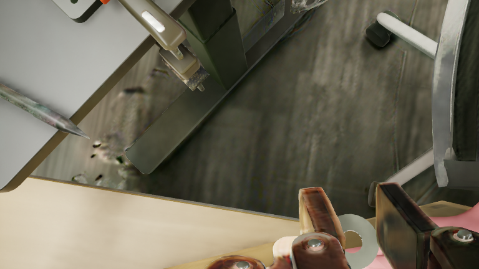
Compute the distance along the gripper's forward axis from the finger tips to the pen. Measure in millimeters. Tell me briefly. Looks like 210 millimetres.
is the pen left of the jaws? Yes
